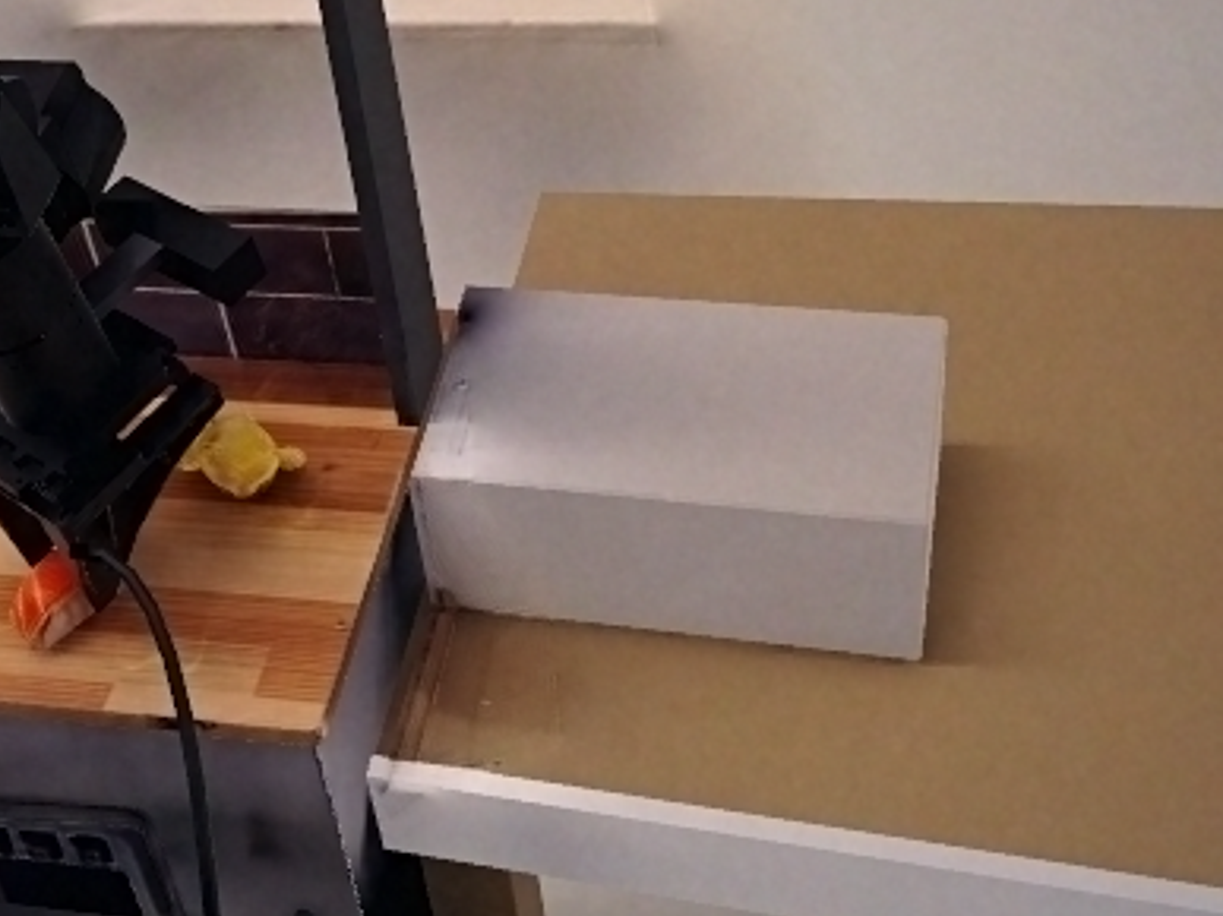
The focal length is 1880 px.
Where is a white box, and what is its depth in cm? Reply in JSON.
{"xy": [823, 529], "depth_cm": 93.3}
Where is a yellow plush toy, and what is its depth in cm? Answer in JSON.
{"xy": [238, 450], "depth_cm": 93.8}
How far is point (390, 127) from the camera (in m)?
0.913
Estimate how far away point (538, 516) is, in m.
0.979
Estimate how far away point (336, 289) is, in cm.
99.8
